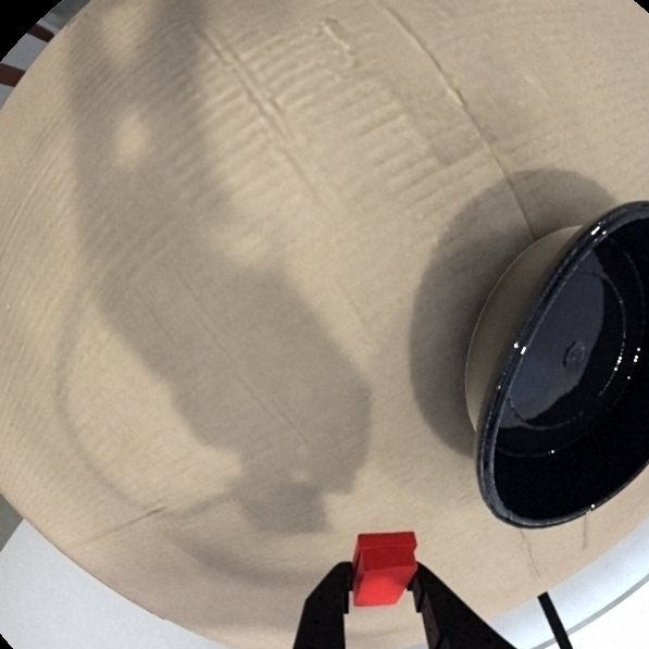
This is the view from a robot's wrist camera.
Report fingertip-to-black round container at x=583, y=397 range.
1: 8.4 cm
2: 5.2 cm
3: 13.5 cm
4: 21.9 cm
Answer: 3
